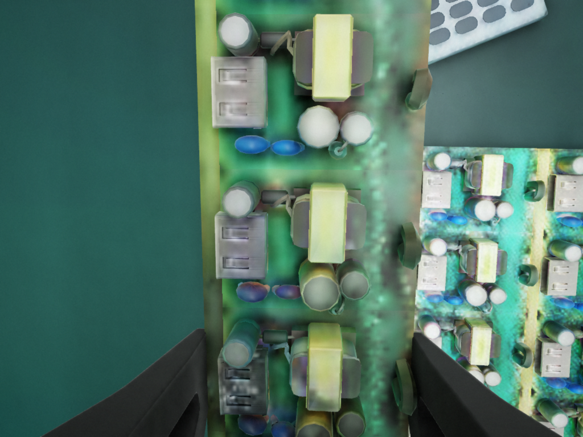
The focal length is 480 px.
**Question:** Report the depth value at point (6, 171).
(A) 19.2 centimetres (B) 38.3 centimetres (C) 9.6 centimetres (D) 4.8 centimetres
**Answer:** (A)

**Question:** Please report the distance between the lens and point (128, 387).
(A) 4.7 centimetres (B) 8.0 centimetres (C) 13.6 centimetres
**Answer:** (B)

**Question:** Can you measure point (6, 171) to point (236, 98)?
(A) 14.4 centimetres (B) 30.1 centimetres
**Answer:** (A)

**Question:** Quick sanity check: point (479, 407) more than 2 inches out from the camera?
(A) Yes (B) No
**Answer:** (A)

